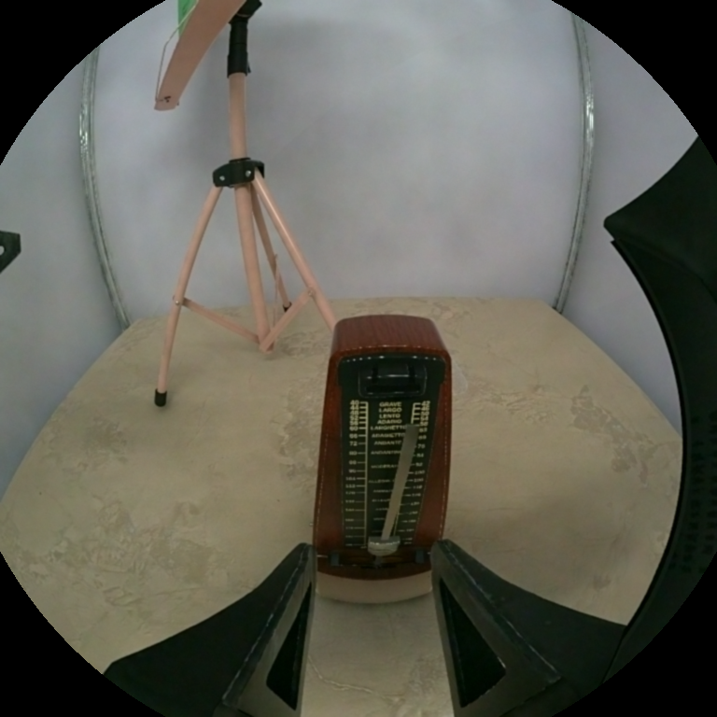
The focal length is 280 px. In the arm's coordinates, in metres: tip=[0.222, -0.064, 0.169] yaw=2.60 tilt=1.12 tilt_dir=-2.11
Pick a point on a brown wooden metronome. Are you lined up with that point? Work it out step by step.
Brown wooden metronome: at (371, 479)
Going straight down, the gripper lands at: (368, 587)
Gap right in the picture ≈ -0.001 m
Gap up in the picture ≈ 0.032 m
Picture right, in the arm's axes = (cos(yaw), sin(yaw)) = (cos(2.60), sin(2.60)) = (-0.857, 0.516)
Picture up, in the arm's axes = (-sin(yaw), cos(yaw)) = (-0.516, -0.857)
Move = gap right × picture right + gap up × picture up = -0.001 × (-0.857, 0.516) + 0.032 × (-0.516, -0.857) = (-0.016, -0.028) m
Goal = tip + move = (0.222, -0.064) + (-0.016, -0.028) = (0.206, -0.092) m
Distance to move = √((-0.016)² + (-0.028)²) = 0.032 m
Lined up (within 0.02 m)? 0.032 ≥ 0.02, so no
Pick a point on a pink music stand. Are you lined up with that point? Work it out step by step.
Pink music stand: at (246, 169)
Going straight down, the gripper lands at: (368, 587)
Gap right in the picture ≈ -0.124 m
Gap up in the picture ≈ 0.285 m
Picture right, in the arm's axes = (cos(yaw), sin(yaw)) = (cos(2.60), sin(2.60)) = (-0.857, 0.516)
Picture up, in the arm's axes = (-sin(yaw), cos(yaw)) = (-0.516, -0.857)
Move = gap right × picture right + gap up × picture up = -0.124 × (-0.857, 0.516) + 0.285 × (-0.516, -0.857) = (-0.041, -0.308) m
Goal = tip + move = (0.222, -0.064) + (-0.041, -0.308) = (0.181, -0.372) m
Distance to move = √((-0.041)² + (-0.308)²) = 0.311 m
Lined up (within 0.02 m)? 0.311 ≥ 0.02, so no
